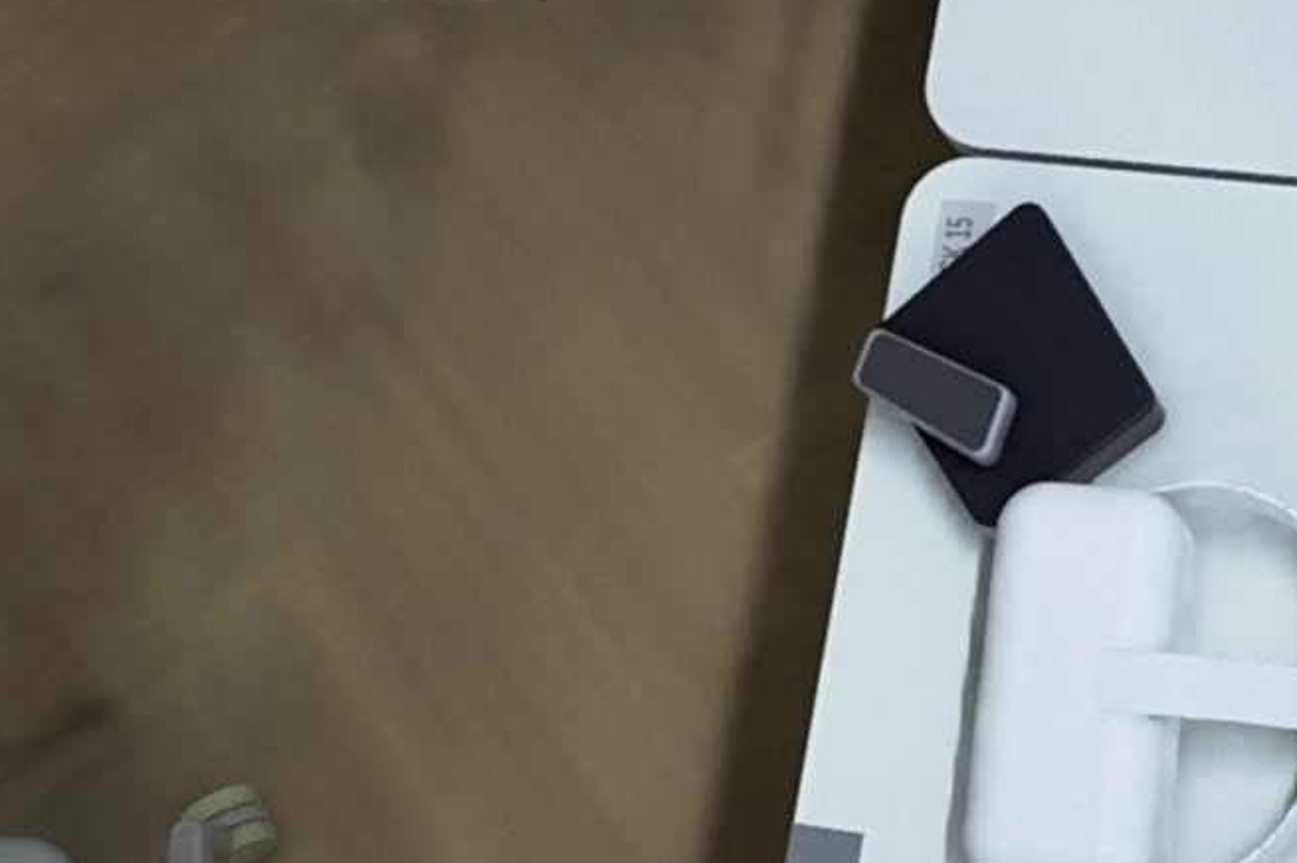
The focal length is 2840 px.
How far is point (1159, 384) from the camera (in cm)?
138.7
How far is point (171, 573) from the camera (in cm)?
225.0
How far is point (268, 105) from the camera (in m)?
2.367
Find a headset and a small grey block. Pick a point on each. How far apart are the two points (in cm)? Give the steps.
Headset: at (1105, 780), depth ≈ 125.2 cm
Small grey block: at (897, 363), depth ≈ 135.4 cm
Gap across the image ≈ 20.1 cm
Depth gap = 135.4 − 125.2 = 10.2 cm
Total distance = √(gap across the image² + depth gap²) = √(20.1² + 10.2²) = 22.5 cm
